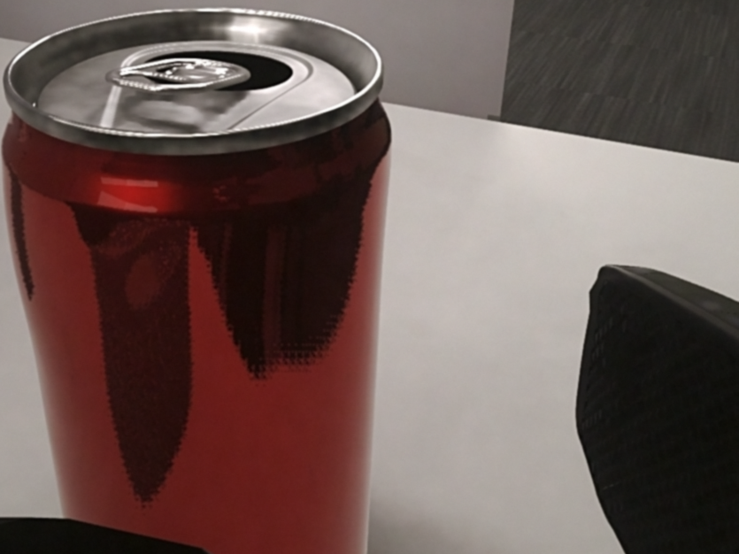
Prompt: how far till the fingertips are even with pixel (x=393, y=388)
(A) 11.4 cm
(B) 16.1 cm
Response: B

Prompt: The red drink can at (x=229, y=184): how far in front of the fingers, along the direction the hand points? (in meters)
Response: 0.007 m

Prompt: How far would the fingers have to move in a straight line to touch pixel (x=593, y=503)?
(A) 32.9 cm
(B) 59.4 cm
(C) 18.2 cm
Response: C

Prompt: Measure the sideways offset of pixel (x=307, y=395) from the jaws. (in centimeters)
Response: right by 1.3 cm

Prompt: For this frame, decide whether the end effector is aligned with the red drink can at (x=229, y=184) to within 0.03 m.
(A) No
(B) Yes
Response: B

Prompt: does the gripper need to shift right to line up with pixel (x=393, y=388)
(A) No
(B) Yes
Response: B

